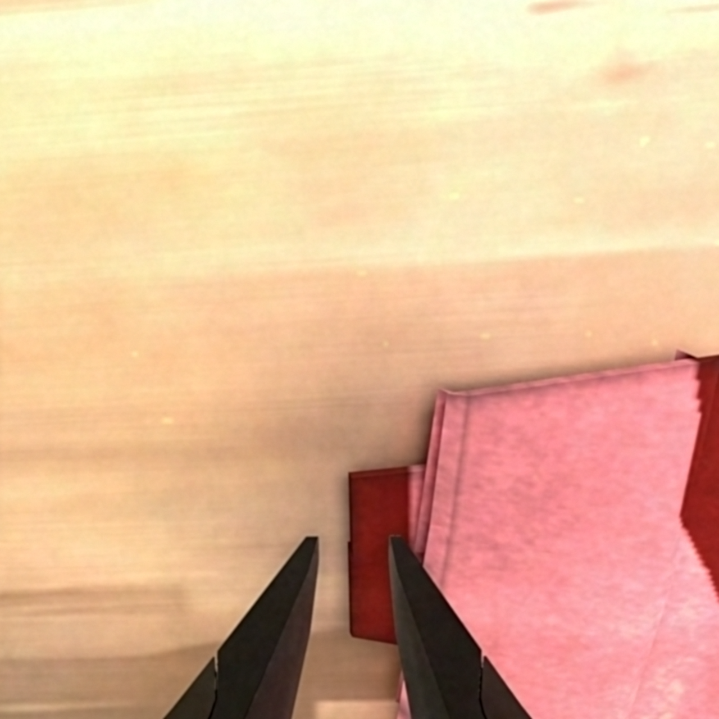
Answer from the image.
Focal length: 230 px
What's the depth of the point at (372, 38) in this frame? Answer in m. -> 0.074
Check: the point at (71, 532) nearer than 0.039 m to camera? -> No
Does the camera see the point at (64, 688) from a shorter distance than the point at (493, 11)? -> No
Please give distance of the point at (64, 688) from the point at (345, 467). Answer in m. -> 0.160
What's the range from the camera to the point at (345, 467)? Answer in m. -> 0.088
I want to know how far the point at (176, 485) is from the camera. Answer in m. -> 0.089
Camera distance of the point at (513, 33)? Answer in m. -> 0.073
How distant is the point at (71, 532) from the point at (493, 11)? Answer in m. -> 0.242
